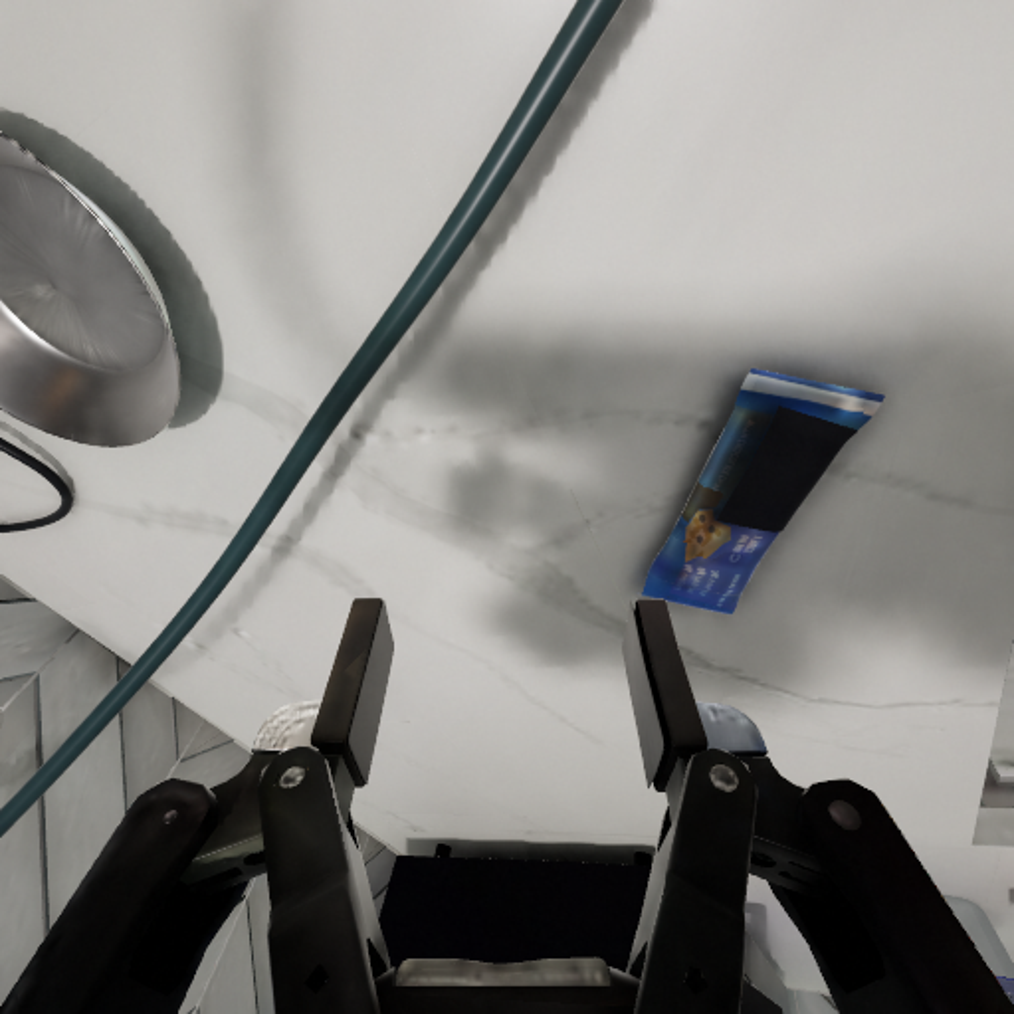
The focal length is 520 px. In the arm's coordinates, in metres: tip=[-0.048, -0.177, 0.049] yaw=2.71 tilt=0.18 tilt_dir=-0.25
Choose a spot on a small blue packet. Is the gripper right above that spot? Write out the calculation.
Small blue packet: at (759, 492)
Going straight down, the gripper lands at: (553, 396)
Offset right in the image: about 0.089 m
Offset up in the image: about -0.028 m
Image right, in the arm's axes = (cos(yaw), sin(yaw)) = (cos(2.71), sin(2.71)) = (-0.908, 0.418)
Image up, in the arm's axes = (-sin(yaw), cos(yaw)) = (-0.418, -0.908)
Move = offset right * image right + offset up * image up = 0.089 * (-0.908, 0.418) + (-0.028) * (-0.418, -0.908) = (-0.069, 0.063) m
New position = tip + move = (-0.048, -0.177) + (-0.069, 0.063) = (-0.117, -0.114) m
Distance to move = sqrt((-0.069)^2 + 0.063^2) = 0.093 m
Lined up (within 0.02 m)? 0.093 >= 0.02, so no
